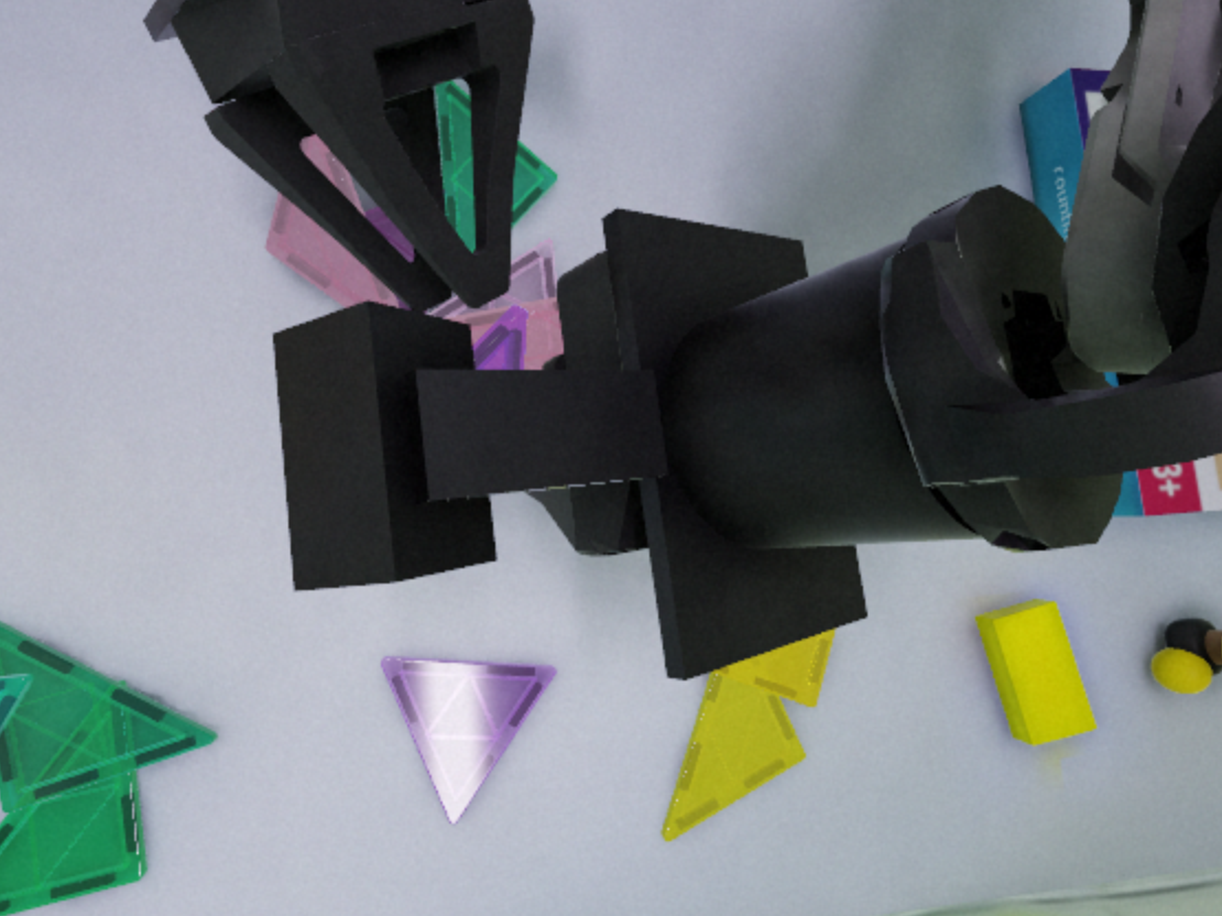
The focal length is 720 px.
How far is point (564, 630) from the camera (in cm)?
30.9
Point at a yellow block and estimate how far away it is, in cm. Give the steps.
Position in the image: (1049, 666)
Edge pixels: (995, 685), (1074, 660)
Size in the image = sqrt((1074 - 995)^2 + (685 - 660)^2) = 83 px
Actual size: about 3.8 cm
Distance = focal length * actual size / size in the image = 720 * 3.8 / 83 = 33.0 cm
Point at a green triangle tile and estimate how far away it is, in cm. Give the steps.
Position in the image: (27, 853)
Edge pixels: (13, 810), (39, 906)
Size in the image = sqrt((39 - 13)^2 + (906 - 810)^2) = 99 px
Actual size: about 3.5 cm
Distance = focal length * actual size / size in the image = 720 * 3.5 / 99 = 25.5 cm
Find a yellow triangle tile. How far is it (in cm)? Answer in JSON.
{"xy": [729, 758], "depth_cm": 31.0}
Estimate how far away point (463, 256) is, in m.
0.204
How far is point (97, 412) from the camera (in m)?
0.284
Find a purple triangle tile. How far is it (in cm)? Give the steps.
Position in the image: (483, 714)
Edge pixels: (460, 816), (469, 660)
Size in the image = sqrt((469 - 460)^2 + (816 - 660)^2) = 156 px
Actual size: about 6.0 cm
Distance = focal length * actual size / size in the image = 720 * 6.0 / 156 = 27.7 cm
